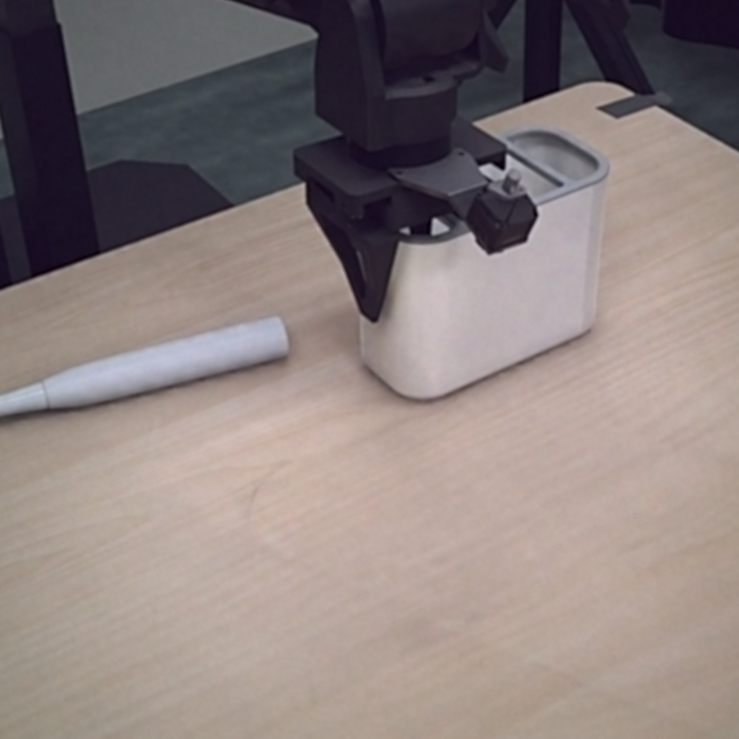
[request] Estimate the distance that separates the spot at [438, 71] and the white electric toothbrush seen at [260, 343].
1) 21.3 centimetres
2) 13.7 centimetres
[reply] 1)
[request] Next: the spot at [493, 713] or the white electric toothbrush seen at [260, 343], which is closer to the camera?
1) the white electric toothbrush seen at [260, 343]
2) the spot at [493, 713]
[reply] 2)
[request] Depth of the spot at [276, 264] from the viewer?
1) 145.4 centimetres
2) 102.9 centimetres
[reply] 2)
[request] Give me the depth of the spot at [376, 570].
1) 144.1 centimetres
2) 79.6 centimetres
[reply] 2)
[request] In three-dimensional space, how far apart are the spot at [667, 400] and the spot at [376, 570]?
1) 10.0 centimetres
2) 46.3 centimetres
3) 21.5 centimetres
[reply] 3)
[request] So how far away from us is the spot at [653, 397] in this picture?
1) 150.7 centimetres
2) 53.7 centimetres
3) 90.0 centimetres
[reply] 3)
[request] What's the camera's distance to the spot at [694, 511]?
1) 119.0 centimetres
2) 82.2 centimetres
3) 172.2 centimetres
[reply] 2)
